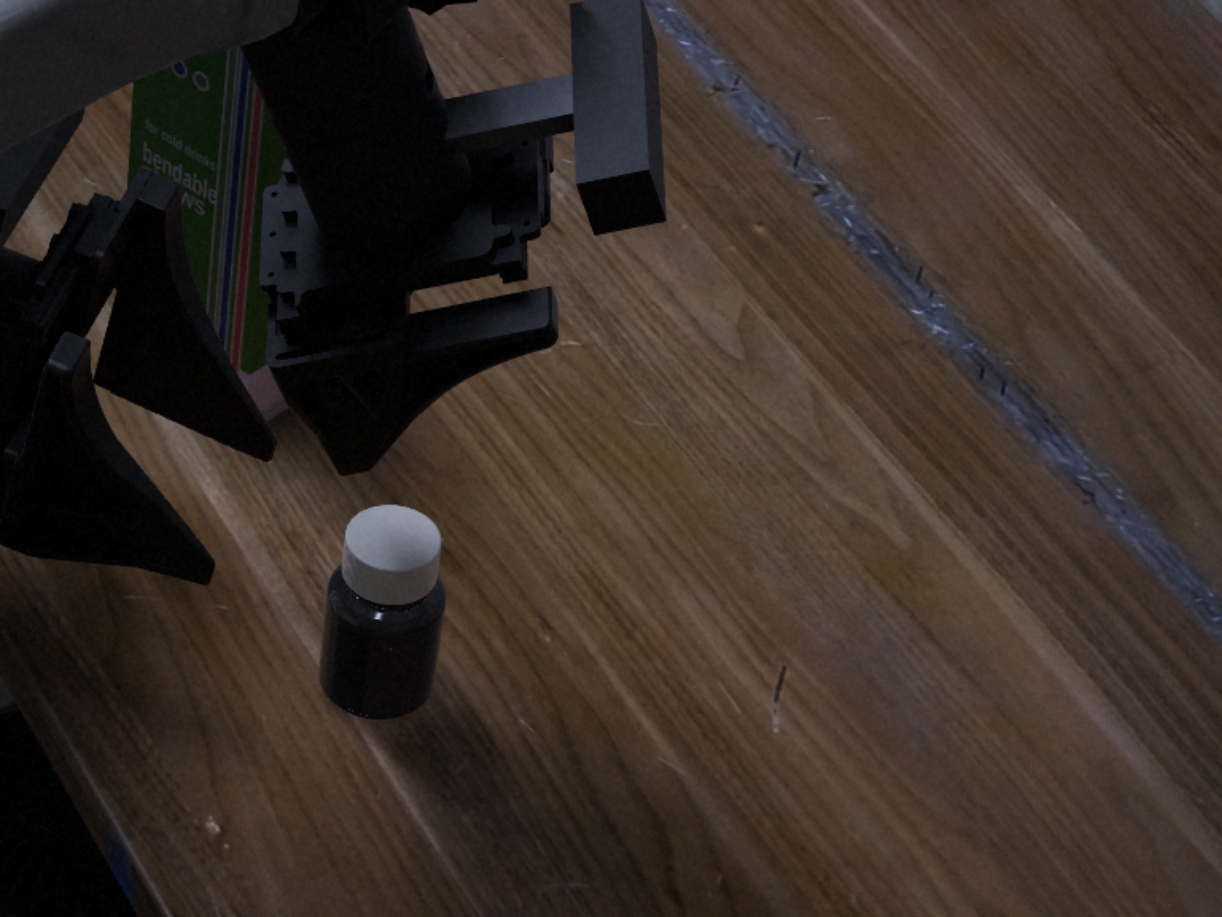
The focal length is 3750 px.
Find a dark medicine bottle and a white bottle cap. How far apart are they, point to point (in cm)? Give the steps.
Dark medicine bottle: pixel (366, 683), depth ≈ 146.1 cm
White bottle cap: pixel (377, 565), depth ≈ 142.6 cm
Offset in the image plane ≈ 4.7 cm
Depth offset = 146.1 − 142.6 = 3.5 cm
Total distance = √(offset in the image plane² + depth offset²) = √(4.7² + 3.5²) = 5.9 cm
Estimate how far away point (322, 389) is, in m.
1.327
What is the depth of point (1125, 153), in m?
1.821
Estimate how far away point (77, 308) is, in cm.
142.0
